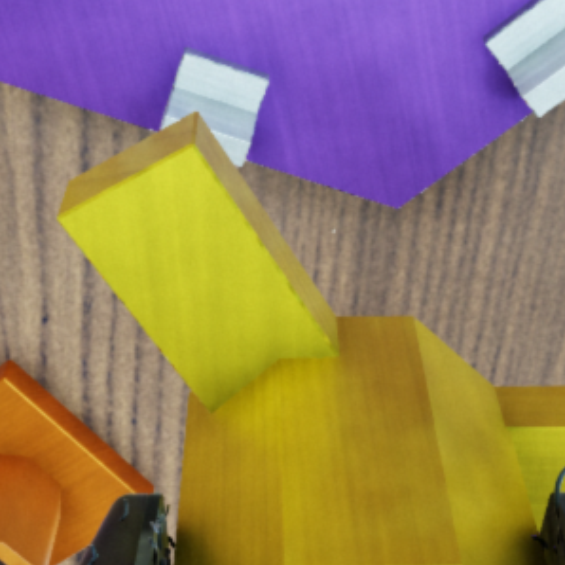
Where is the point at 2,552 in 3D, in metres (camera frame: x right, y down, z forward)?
(-0.060, 0.058, 0.244)

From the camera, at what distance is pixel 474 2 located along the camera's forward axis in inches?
7.85

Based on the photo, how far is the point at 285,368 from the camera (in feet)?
0.39

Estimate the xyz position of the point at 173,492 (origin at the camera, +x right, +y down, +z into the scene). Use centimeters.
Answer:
(-2.7, 5.2, 28.3)

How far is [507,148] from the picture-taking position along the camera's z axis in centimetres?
23.3

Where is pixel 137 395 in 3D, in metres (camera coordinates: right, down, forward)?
(-0.034, 0.026, 0.267)

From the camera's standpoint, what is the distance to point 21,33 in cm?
20.3

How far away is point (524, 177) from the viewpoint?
0.24m

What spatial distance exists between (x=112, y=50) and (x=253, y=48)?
2.5cm

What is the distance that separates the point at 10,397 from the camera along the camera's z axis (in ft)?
0.84

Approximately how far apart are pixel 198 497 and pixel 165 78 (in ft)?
0.36

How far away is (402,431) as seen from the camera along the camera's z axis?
0.11m

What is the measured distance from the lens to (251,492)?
0.11m

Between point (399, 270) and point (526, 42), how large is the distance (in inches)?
2.56

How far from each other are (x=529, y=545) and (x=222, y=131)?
0.11 meters

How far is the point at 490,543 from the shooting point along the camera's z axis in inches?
4.06
